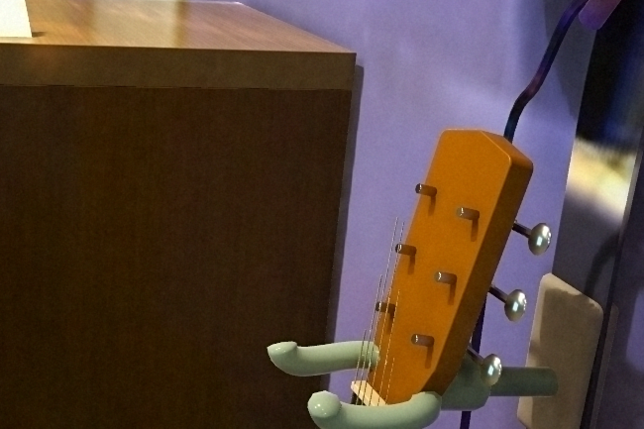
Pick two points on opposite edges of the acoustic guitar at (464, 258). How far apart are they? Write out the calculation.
Actual span: about 14.0 cm
Opposite edges: (427, 391), (500, 134)
Apparent span = sqrt((500 - 427)^2 + (391 - 134)^2) = 267 px
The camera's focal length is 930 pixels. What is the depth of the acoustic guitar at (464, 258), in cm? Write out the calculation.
Distance = focal length * actual span / apparent span = 930 * 14.0 / 267 = 48.8 cm
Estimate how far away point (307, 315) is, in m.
0.897
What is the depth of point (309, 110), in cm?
83.1
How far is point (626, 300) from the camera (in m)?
0.517
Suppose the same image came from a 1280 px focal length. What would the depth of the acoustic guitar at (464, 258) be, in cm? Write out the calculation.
Distance = focal length * actual span / apparent span = 1280 * 14.0 / 267 = 67.1 cm
